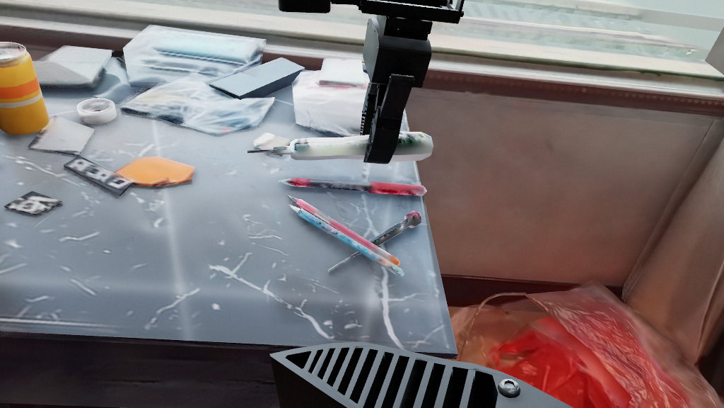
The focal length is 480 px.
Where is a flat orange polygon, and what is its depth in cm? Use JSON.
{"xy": [142, 174], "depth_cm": 53.2}
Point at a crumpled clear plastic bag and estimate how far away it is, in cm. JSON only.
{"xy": [174, 103], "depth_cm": 64.1}
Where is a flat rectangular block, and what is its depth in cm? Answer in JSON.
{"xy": [251, 79], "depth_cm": 72.4}
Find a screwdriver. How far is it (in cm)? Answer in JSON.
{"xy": [382, 237], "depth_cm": 48.6}
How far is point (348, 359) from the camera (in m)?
0.094
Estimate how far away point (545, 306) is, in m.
0.967
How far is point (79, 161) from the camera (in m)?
0.540
